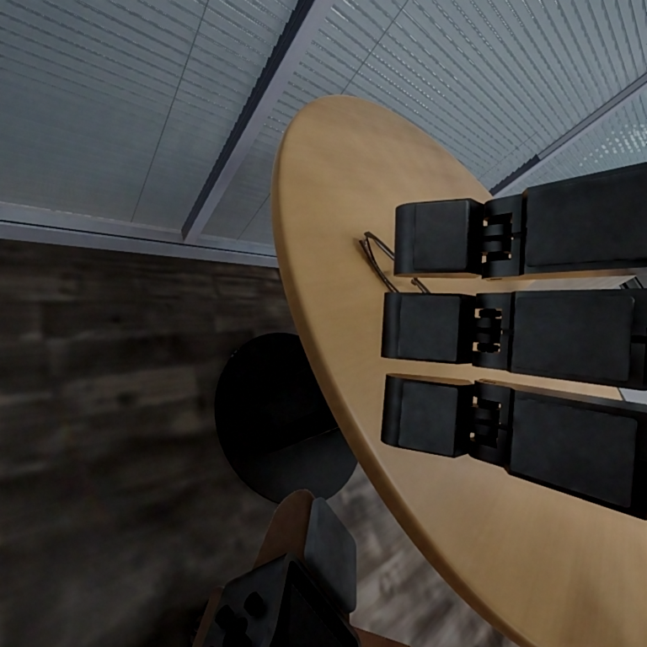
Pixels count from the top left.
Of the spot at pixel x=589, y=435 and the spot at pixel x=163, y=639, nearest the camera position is the spot at pixel x=589, y=435.
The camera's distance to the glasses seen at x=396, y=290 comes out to 42.2 cm.
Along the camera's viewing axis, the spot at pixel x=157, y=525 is 79.1 cm out.
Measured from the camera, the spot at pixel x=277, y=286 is 136.5 cm away.
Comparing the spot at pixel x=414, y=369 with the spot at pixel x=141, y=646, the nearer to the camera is the spot at pixel x=414, y=369.
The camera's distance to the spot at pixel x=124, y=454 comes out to 81.2 cm.
